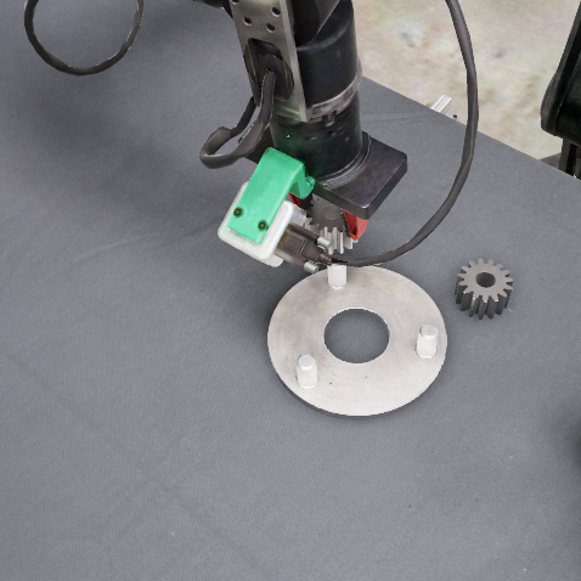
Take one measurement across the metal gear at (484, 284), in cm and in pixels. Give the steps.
Physical size: about 4.4 cm
Opposite edges: (477, 313), (491, 258)
Apparent size = sqrt((491 - 477)^2 + (313 - 258)^2) = 57 px
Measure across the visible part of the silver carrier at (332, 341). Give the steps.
Physical size: about 13.6 cm
Opposite edges: (267, 337), (445, 348)
Apparent size = sqrt((445 - 267)^2 + (348 - 337)^2) = 178 px
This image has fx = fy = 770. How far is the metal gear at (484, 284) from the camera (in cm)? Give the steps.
Depth = focal length * physical size / apparent size = 770 * 4.4 / 57 = 59.4 cm
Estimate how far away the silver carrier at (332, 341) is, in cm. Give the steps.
Depth = focal length * physical size / apparent size = 770 * 13.6 / 178 = 58.8 cm
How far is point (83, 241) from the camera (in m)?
0.671
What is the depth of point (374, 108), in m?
0.754
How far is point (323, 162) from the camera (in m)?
0.481
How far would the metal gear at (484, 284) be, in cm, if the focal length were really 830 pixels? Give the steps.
Depth = focal length * physical size / apparent size = 830 * 4.4 / 57 = 64.1 cm
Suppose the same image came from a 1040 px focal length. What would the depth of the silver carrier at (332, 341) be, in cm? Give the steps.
Depth = focal length * physical size / apparent size = 1040 * 13.6 / 178 = 79.5 cm
